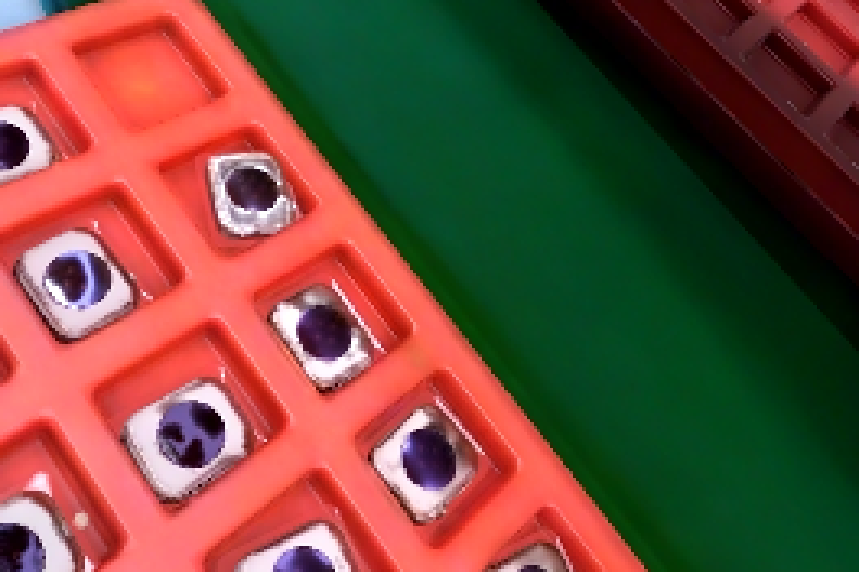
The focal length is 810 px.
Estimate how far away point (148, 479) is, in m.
0.297
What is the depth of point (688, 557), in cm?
39.0
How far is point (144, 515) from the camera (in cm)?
28.6
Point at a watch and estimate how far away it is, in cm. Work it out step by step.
Location: (177, 459)
Endpoints: (136, 467), (241, 399)
Apparent size = √((241 - 136)² + (467 - 399)²) = 125 px
Actual size ≈ 4.6 cm
Depth = focal length × actual size / apparent size = 810 × 4.6 / 125 = 29.8 cm
